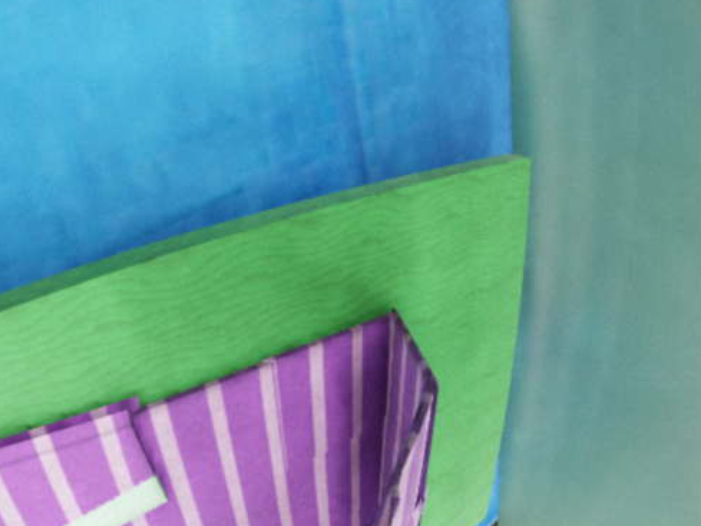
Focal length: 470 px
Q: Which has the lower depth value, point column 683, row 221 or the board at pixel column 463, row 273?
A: The board at pixel column 463, row 273.
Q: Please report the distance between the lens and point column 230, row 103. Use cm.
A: 25.3cm.
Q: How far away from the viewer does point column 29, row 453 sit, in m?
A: 0.137m.
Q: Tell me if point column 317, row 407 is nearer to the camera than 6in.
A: No.
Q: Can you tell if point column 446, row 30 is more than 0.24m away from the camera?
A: Yes.
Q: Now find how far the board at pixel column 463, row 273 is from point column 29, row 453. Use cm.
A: 25.6cm.
